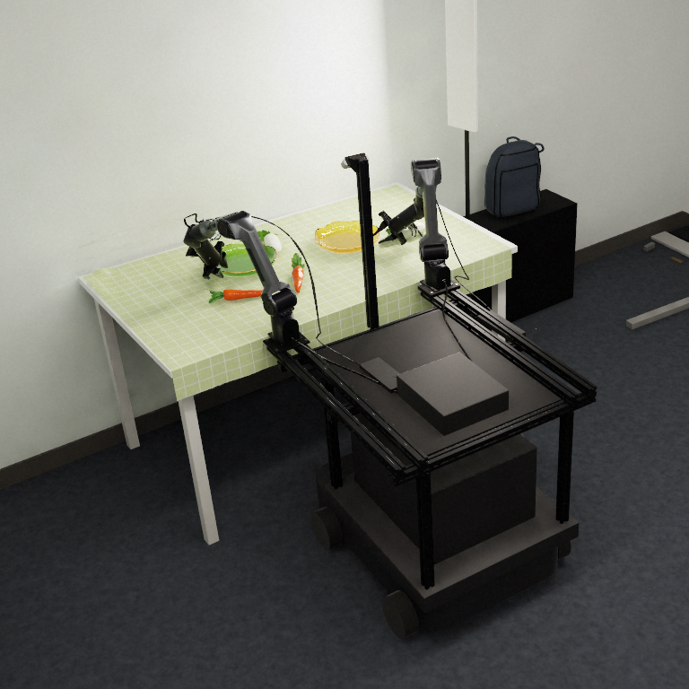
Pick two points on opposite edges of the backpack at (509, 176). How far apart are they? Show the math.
Real size ≈ 25.4 cm
Edges: (485, 175), (540, 179)
Size in the image = sqrt((540 - 485)^2 + (179 - 175)^2) = 55 px
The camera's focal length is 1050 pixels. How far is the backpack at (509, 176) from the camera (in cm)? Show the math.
Distance from the camera = focal length * real size / size in the image = 1050 * 25.4 / 55 = 484.9 cm
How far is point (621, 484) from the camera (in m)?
3.913
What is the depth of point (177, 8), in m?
3.616
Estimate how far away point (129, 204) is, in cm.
380.6
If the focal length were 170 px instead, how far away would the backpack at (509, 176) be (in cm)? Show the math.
Distance from the camera = focal length * real size / size in the image = 170 * 25.4 / 55 = 78.5 cm
